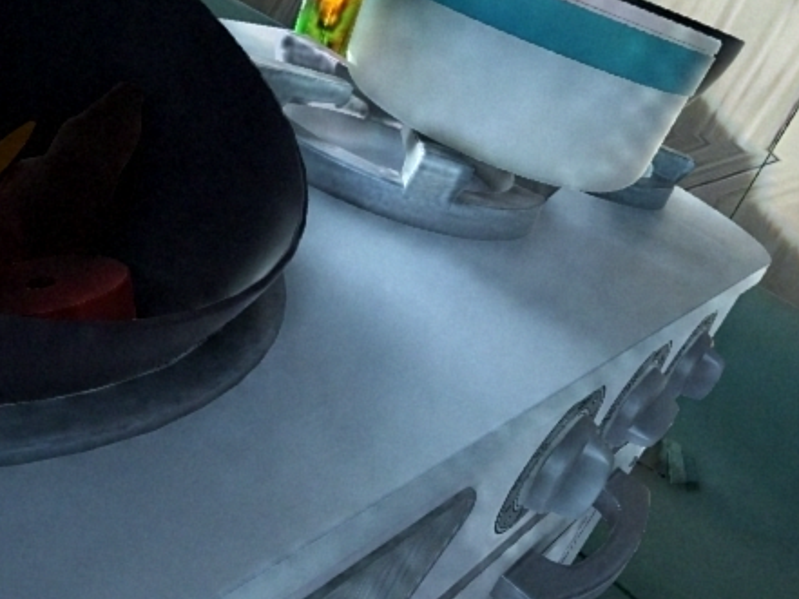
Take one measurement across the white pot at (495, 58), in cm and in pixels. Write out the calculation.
True size ≈ 11.0 cm
Edge pixels: (362, 5), (670, 128)
Apparent size = √((670 − 362)² + (128 − 5)²) = 332 px
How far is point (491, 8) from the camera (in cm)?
23.1
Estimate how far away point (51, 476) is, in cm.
11.2
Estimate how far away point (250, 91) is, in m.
0.216
